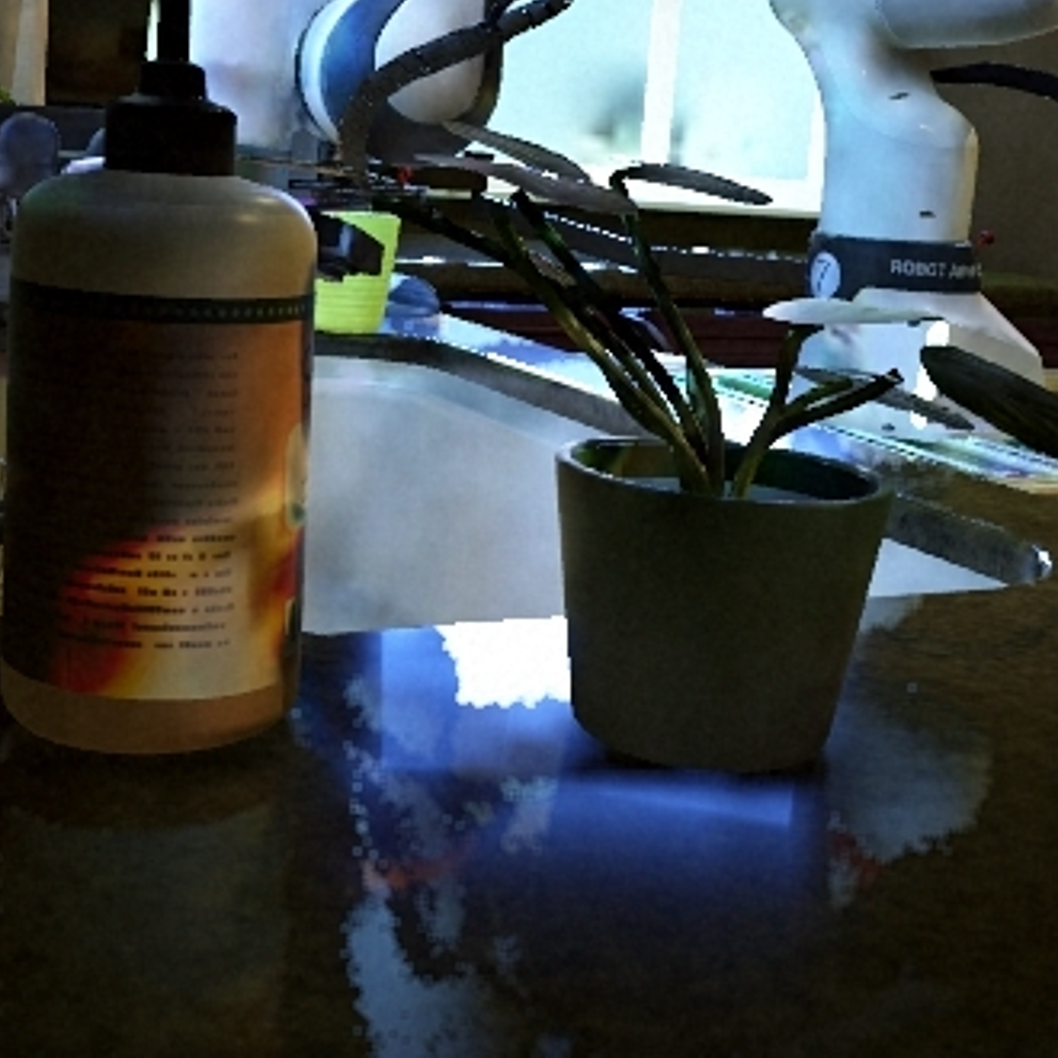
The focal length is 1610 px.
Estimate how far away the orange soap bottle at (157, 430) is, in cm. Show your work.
Actual size ≈ 12.5 cm
Opposite edges: (146, 753), (166, 173)
Size in the image = √((166 - 146)² + (753 - 173)²) = 580 px
Distance from the camera = focal length · actual size / size in the image = 1610 · 12.5 / 580 = 34.7 cm
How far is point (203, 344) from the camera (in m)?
0.337
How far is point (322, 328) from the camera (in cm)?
119.2
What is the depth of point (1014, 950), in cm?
29.5
